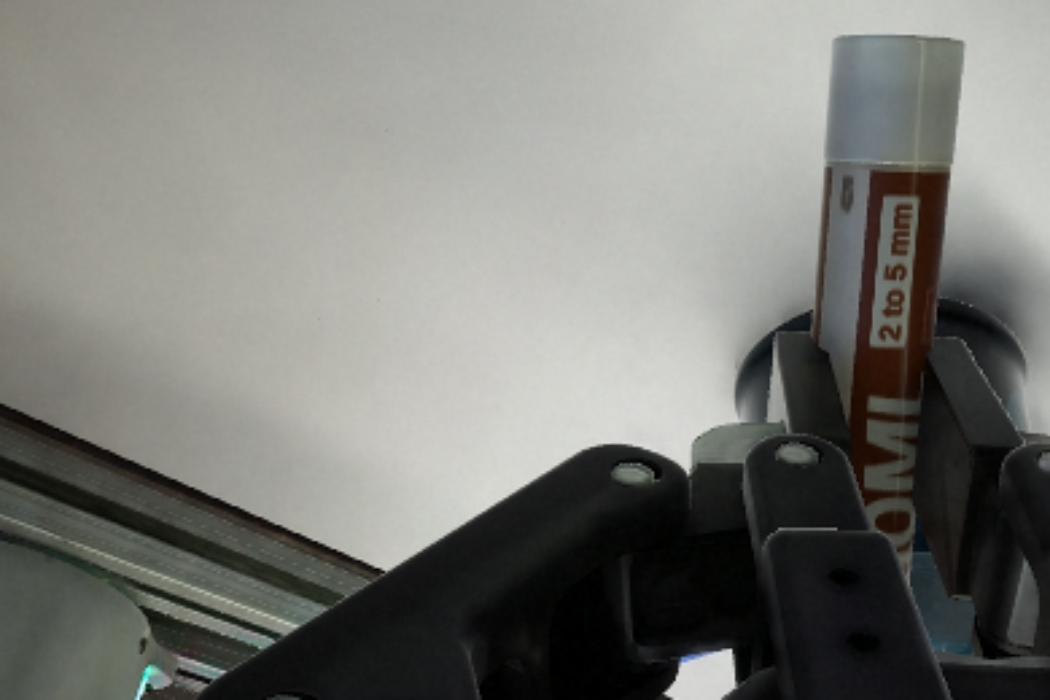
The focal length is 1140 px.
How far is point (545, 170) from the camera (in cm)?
33.5
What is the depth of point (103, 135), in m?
0.329
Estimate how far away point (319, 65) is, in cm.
30.6
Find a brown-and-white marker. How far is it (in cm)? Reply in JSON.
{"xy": [884, 297], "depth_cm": 15.5}
